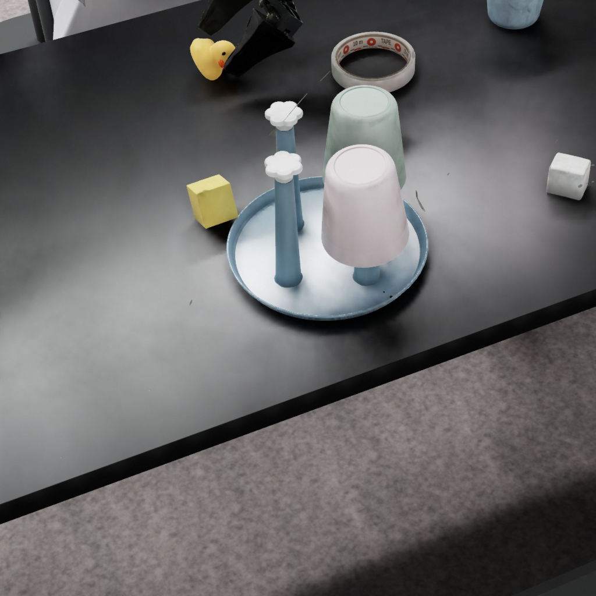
Tell me the distance between the camera and the yellow block located at (212, 209). Use inches. No need to be exact. 43
Tell me the distance between the camera and the white block located at (564, 177). Use inches. No need to be exact. 43
Tell me the distance between the camera and the pinkish white cup located at (373, 216). Use inches. No need to be exact. 37
Tell me the distance between the camera and point (38, 366). Use inches. No need to be exact. 39
Tell me the distance between the camera and the white tape roll located at (381, 41). Use inches. No need to be exact. 50
